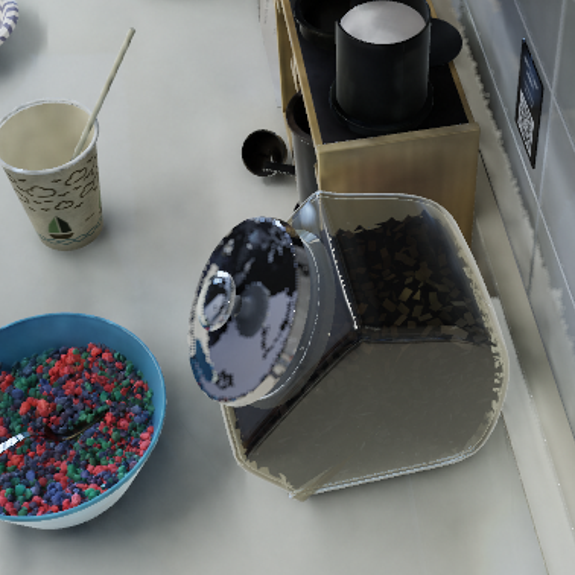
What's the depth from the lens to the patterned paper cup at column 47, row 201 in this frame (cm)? 107
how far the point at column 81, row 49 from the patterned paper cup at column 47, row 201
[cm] 28
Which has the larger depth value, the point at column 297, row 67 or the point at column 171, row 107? point at column 171, row 107
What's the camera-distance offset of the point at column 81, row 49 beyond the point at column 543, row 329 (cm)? 39
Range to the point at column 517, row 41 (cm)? 85
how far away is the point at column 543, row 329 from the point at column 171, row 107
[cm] 48
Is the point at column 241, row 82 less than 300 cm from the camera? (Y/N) Y.
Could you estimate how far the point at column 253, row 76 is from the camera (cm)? 126
